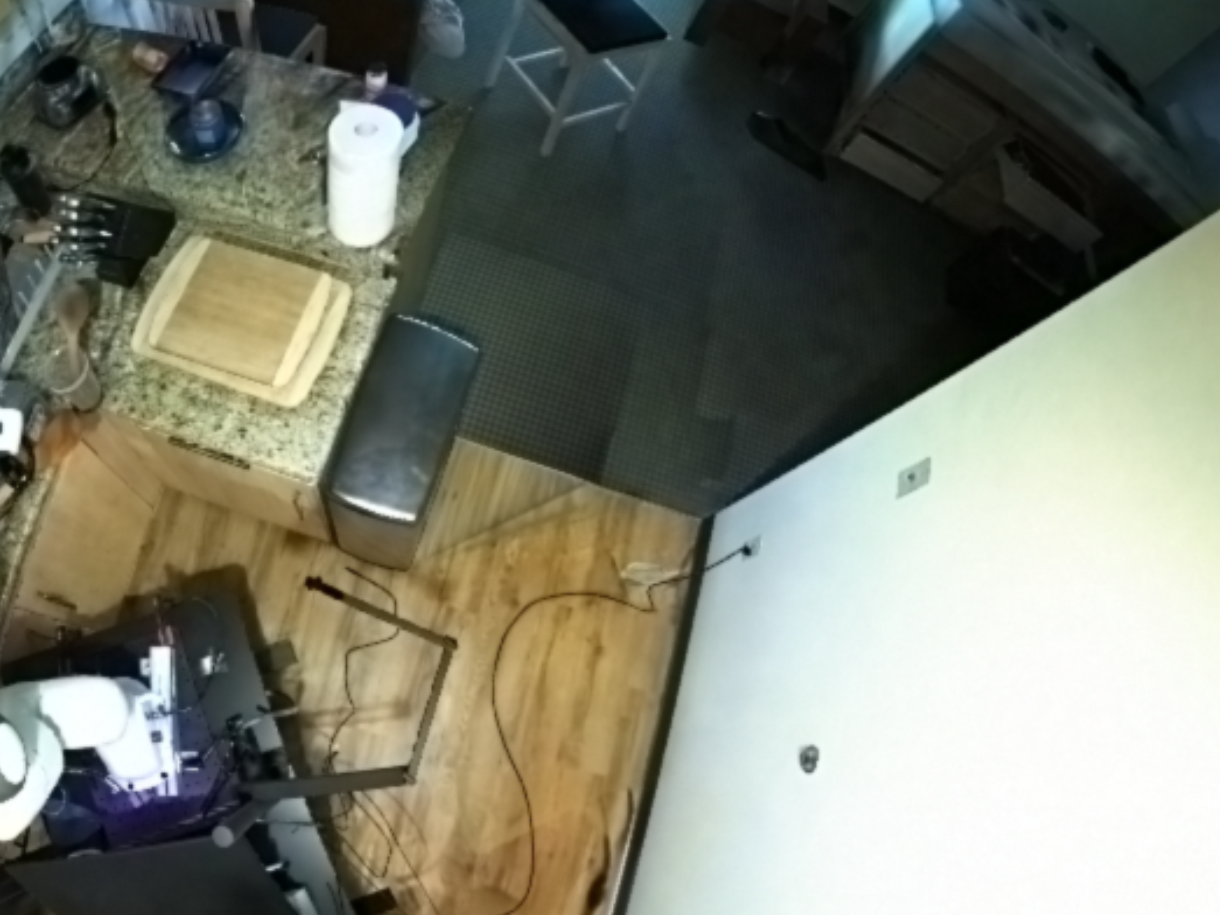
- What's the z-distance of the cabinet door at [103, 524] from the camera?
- approx. 5.0 feet
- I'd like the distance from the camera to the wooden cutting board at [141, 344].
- approx. 4.2 feet
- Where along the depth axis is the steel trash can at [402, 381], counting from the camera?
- approx. 5.5 feet
